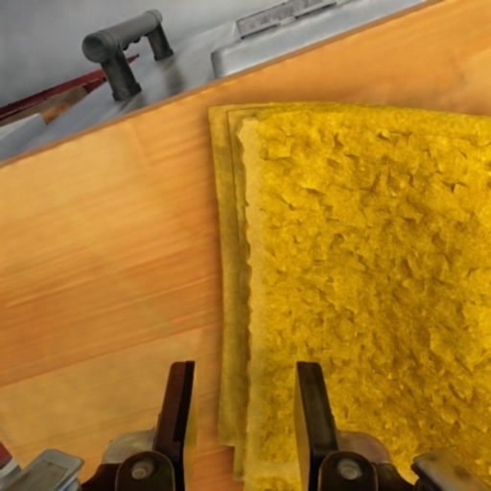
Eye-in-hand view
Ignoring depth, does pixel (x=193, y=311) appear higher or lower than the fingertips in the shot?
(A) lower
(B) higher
(B) higher
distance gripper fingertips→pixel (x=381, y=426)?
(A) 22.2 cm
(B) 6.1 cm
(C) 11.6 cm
(B) 6.1 cm
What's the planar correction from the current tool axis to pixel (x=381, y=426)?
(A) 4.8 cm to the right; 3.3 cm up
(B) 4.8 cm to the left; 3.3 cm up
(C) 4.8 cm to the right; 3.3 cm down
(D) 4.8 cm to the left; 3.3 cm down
(C) 4.8 cm to the right; 3.3 cm down
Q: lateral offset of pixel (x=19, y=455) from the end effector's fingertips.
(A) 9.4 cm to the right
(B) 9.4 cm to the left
(B) 9.4 cm to the left
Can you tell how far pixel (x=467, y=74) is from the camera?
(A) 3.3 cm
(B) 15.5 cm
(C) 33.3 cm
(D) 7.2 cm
(B) 15.5 cm
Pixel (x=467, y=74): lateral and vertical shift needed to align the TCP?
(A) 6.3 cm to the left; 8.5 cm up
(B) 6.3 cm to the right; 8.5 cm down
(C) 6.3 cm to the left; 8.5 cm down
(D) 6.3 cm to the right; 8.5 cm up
(D) 6.3 cm to the right; 8.5 cm up
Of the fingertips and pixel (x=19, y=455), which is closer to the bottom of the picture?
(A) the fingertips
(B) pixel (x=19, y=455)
(B) pixel (x=19, y=455)
